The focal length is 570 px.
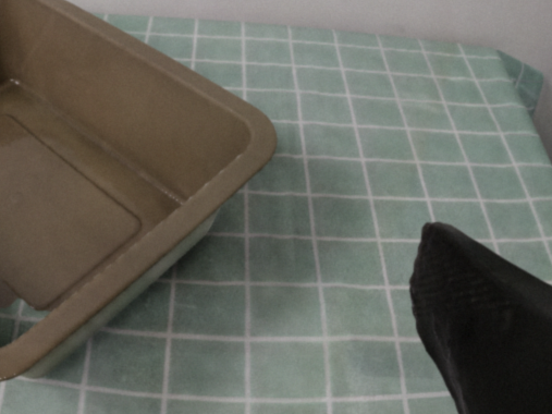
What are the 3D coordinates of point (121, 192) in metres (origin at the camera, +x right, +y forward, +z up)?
(-0.111, 0.399, 0.010)

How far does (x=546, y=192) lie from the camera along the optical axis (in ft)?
1.491

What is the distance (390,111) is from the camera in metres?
0.497

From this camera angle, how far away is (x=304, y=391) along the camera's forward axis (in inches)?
12.84

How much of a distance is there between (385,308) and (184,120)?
0.182 meters

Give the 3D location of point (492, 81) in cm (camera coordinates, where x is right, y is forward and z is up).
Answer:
(22.6, 54.7, 12.3)

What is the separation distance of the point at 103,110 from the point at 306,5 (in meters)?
0.254

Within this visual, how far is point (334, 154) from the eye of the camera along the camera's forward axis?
1.491ft

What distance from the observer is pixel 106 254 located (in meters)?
0.363

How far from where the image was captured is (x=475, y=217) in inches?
16.89

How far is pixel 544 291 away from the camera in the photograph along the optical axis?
9.1cm

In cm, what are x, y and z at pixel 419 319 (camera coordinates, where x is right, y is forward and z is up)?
(3.2, 12.3, -2.6)

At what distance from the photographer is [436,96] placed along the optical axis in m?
0.520

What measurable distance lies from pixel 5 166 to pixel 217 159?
17.0cm

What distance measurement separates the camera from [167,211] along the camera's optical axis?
0.393m

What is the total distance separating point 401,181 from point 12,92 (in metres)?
0.339
